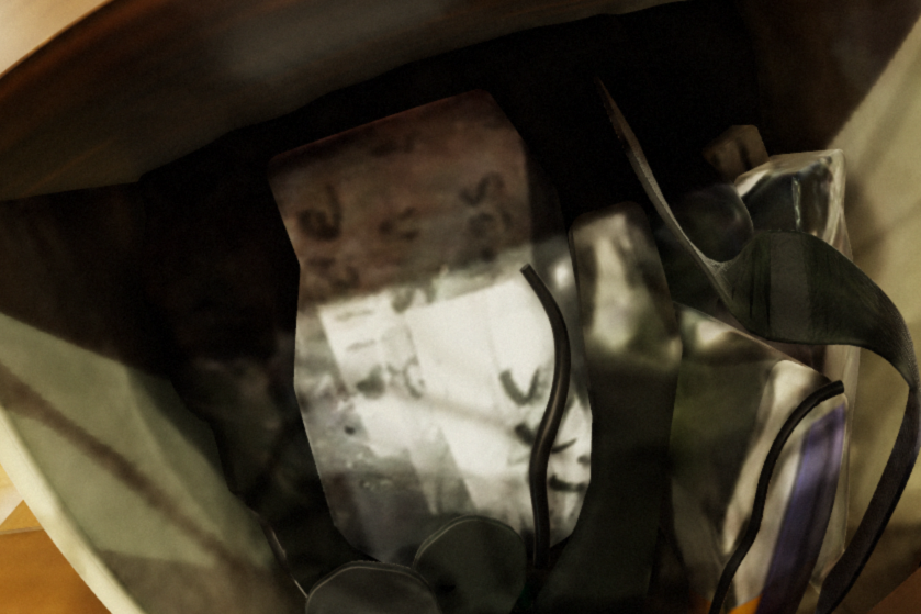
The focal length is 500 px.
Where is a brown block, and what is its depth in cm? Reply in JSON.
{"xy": [729, 145], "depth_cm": 16.1}
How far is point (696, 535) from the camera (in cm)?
13.7
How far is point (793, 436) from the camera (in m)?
0.105
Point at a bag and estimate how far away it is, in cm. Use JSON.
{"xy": [412, 341], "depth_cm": 16.0}
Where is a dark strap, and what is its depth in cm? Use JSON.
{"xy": [770, 270], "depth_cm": 9.6}
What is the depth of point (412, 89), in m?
0.169
